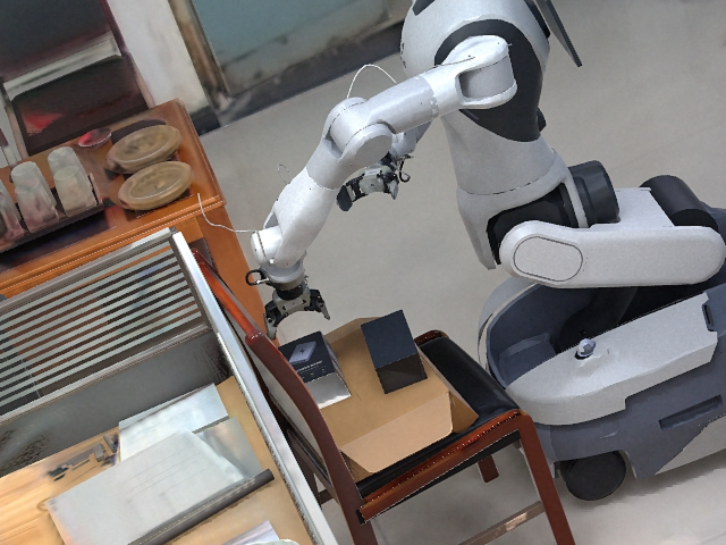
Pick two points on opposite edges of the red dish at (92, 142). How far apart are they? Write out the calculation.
True span: about 9.4 cm
Edge pixels: (81, 146), (110, 131)
Span in the image = sqrt((110 - 81)^2 + (146 - 131)^2) = 33 px
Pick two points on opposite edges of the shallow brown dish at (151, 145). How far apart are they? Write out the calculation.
True span: about 20.9 cm
Edge pixels: (107, 163), (180, 134)
Span in the image = sqrt((180 - 107)^2 + (163 - 134)^2) = 79 px
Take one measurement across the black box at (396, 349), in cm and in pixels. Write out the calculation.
True span: about 9.5 cm
Edge pixels: (372, 359), (414, 343)
Span in the image = sqrt((414 - 372)^2 + (359 - 343)^2) = 45 px
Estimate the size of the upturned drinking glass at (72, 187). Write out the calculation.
True span: about 12.2 cm
Edge pixels: (64, 168), (82, 210)
Span in the image = sqrt((82 - 64)^2 + (210 - 168)^2) = 46 px
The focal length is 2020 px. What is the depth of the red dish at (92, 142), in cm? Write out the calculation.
Depth = focal length * true span / span in the image = 2020 * 9.4 / 33 = 575.4 cm
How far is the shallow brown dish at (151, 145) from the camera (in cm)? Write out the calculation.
Depth = focal length * true span / span in the image = 2020 * 20.9 / 79 = 534.4 cm
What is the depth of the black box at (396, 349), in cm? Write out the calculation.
Depth = focal length * true span / span in the image = 2020 * 9.5 / 45 = 426.4 cm
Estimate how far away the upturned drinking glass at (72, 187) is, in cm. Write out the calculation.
Depth = focal length * true span / span in the image = 2020 * 12.2 / 46 = 535.7 cm
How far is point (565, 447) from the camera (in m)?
4.434
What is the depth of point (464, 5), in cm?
409.6
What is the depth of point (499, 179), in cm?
428.5
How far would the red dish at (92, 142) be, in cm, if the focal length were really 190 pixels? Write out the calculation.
Depth = focal length * true span / span in the image = 190 * 9.4 / 33 = 54.1 cm
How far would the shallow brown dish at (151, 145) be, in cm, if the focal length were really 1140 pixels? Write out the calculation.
Depth = focal length * true span / span in the image = 1140 * 20.9 / 79 = 301.6 cm
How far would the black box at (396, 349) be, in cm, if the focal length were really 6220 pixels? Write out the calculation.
Depth = focal length * true span / span in the image = 6220 * 9.5 / 45 = 1313.1 cm
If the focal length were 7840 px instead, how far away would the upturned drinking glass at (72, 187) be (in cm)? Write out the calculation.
Depth = focal length * true span / span in the image = 7840 * 12.2 / 46 = 2079.3 cm
